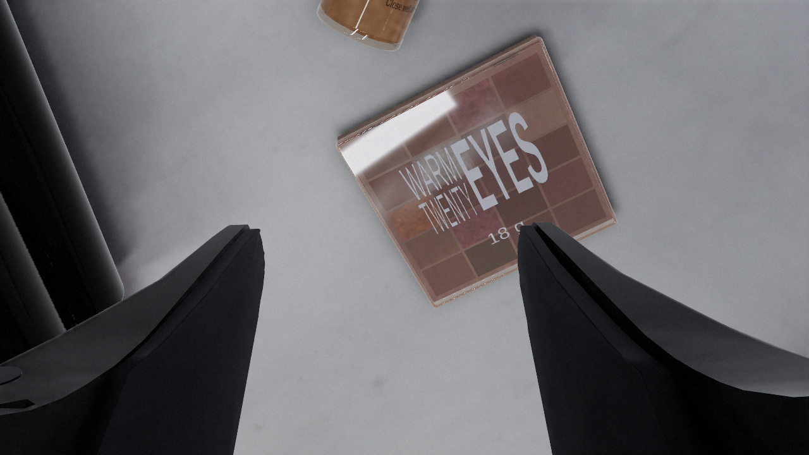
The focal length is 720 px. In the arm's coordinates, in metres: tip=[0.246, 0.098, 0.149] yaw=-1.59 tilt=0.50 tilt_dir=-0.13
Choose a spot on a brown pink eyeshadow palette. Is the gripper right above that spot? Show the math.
Brown pink eyeshadow palette: at (495, 164)
Spot straight below the gripper: (362, 32)
Error right in the picture ≈ 0.061 m
Error up in the picture ≈ -0.070 m
Picture right, in the arm's axes = (cos(yaw), sin(yaw)) = (cos(-1.59), sin(-1.59)) = (-0.019, -1.000)
Picture up, in the arm's axes = (-sin(yaw), cos(yaw)) = (1.000, -0.019)
Move = error right · picture right + error up · picture up = 0.061 · (-0.019, -1.000) + (-0.070) · (1.000, -0.019) = (-0.071, -0.060) m
New position = tip + move = (0.246, 0.098) + (-0.071, -0.060) = (0.175, 0.038) m
Distance to move = √((-0.071)² + (-0.060)²) = 0.093 m
Lined up (within 0.02 m)? 0.093 ≥ 0.02, so no
